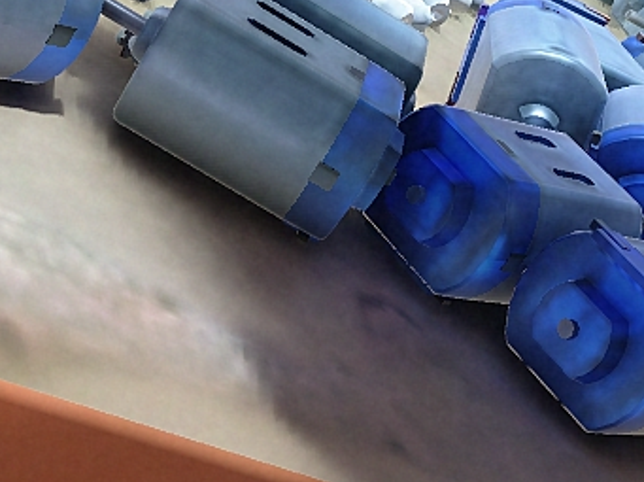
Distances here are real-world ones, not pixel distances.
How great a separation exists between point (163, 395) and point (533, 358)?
5.2 centimetres

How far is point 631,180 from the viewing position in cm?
20.7

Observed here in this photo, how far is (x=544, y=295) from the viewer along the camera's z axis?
0.574 ft

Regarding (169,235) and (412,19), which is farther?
(412,19)

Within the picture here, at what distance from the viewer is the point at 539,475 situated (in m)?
0.161

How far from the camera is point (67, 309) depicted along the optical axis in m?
0.141

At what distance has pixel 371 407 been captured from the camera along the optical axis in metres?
0.155

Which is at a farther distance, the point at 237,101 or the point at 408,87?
the point at 408,87

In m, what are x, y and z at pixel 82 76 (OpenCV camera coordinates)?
(-0.024, -0.016, 0.180)

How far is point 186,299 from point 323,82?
0.095 ft

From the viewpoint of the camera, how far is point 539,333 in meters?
0.175

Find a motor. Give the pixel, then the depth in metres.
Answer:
(291, 108), 0.169 metres

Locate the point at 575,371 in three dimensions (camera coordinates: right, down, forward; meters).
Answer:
(0.024, 0.012, 0.172)

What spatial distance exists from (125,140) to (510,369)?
0.043 meters

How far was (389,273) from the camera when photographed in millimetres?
181

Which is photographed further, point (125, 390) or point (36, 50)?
point (36, 50)

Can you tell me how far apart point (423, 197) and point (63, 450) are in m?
0.059

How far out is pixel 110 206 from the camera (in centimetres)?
16.0
